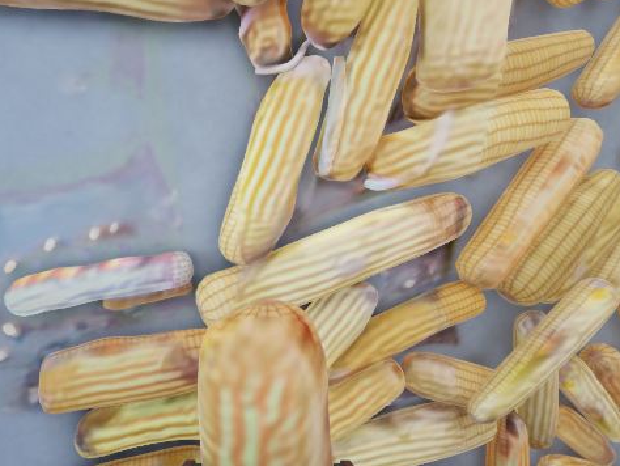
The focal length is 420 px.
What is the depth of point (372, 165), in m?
0.328
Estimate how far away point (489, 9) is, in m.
0.270
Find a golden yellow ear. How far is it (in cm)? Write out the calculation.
Position in the image: (442, 310)
Edge pixels: (389, 309), (409, 347)
Size in pixels = √((409 − 389)² + (347 − 309)²) = 43 px
Physical size ≈ 3.7 cm
Distance from the camera = focal length × physical size / size in pixels = 420 × 3.7 / 43 = 36.1 cm
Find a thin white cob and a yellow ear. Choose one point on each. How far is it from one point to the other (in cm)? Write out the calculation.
Thin white cob: at (79, 280), depth ≈ 28.4 cm
Yellow ear: at (242, 225), depth ≈ 29.6 cm
Offset in the image plane ≈ 11.6 cm
Depth offset = 29.6 − 28.4 = 1.2 cm
Distance = √(offset in the image plane² + depth offset²) = √(11.6² + 1.2²) = 11.7 cm
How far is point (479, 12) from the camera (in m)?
0.270
